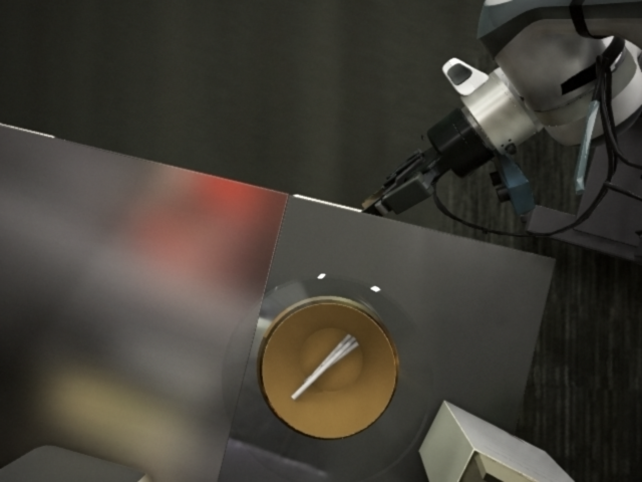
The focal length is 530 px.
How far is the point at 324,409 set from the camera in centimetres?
41.6

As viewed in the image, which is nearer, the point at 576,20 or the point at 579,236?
the point at 576,20

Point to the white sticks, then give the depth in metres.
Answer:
(307,383), 0.414 metres

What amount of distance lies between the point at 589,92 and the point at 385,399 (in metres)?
0.328

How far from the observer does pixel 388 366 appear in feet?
1.303

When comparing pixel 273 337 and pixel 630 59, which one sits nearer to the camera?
pixel 273 337

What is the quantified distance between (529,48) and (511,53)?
0.019 meters

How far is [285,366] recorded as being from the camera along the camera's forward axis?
0.419 metres

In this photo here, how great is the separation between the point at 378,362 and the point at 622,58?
34.9 cm

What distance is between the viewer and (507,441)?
526 mm

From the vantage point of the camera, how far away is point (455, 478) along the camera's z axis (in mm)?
439

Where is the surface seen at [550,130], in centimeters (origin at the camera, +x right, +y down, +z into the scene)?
(22.9, -11.1, 53.0)

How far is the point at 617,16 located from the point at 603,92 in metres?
0.053

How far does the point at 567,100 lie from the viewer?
486 mm

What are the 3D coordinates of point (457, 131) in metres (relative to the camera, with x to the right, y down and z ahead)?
(0.158, -0.127, 0.611)

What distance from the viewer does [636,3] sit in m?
0.343

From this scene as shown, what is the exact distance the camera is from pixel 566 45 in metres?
0.460

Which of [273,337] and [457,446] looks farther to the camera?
[457,446]
